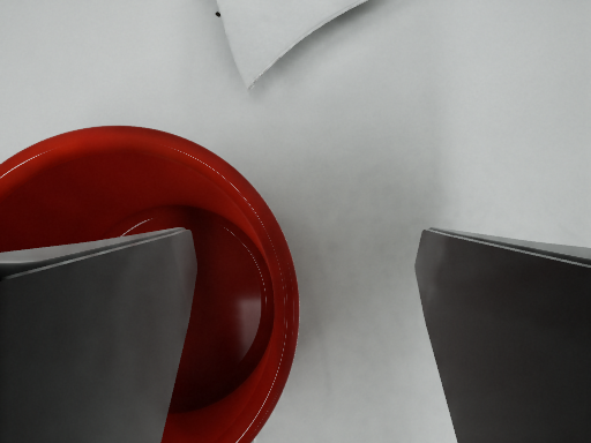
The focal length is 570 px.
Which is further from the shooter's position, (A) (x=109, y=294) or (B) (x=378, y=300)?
(B) (x=378, y=300)

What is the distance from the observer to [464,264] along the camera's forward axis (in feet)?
0.283

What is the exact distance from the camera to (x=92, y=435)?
6.4 centimetres

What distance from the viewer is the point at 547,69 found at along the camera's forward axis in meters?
0.230

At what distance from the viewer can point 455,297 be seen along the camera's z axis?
0.300ft

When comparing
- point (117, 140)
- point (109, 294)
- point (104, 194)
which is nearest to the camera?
point (109, 294)

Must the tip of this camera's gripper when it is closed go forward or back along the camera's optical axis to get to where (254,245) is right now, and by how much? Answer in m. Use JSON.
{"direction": "forward", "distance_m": 0.098}

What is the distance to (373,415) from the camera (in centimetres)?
21.2

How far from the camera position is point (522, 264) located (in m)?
0.066

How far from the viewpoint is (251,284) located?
21.5 centimetres

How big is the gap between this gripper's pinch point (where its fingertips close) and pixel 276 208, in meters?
0.106

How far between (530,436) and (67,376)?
0.170 feet

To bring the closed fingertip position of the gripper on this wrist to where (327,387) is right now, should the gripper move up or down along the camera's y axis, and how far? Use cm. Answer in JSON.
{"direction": "down", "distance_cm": 5.7}

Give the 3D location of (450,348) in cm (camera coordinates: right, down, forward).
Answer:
(2.6, 2.1, 9.5)

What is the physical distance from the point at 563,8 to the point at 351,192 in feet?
0.381

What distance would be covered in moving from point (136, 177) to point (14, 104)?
9.1 cm

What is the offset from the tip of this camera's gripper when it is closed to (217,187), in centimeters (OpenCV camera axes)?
(-2.2, -1.4, 2.8)

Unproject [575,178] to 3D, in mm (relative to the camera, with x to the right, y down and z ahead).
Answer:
(110, -17, 224)

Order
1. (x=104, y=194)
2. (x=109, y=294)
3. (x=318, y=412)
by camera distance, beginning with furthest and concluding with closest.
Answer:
(x=318, y=412), (x=104, y=194), (x=109, y=294)

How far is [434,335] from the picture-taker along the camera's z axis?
0.104 m

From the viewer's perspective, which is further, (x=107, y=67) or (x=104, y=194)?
(x=107, y=67)

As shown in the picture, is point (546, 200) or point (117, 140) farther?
point (546, 200)

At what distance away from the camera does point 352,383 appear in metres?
0.213

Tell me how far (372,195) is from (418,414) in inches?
3.31

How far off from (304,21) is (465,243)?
149 mm

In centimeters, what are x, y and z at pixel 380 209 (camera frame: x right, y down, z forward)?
(3.3, -0.5, 22.2)
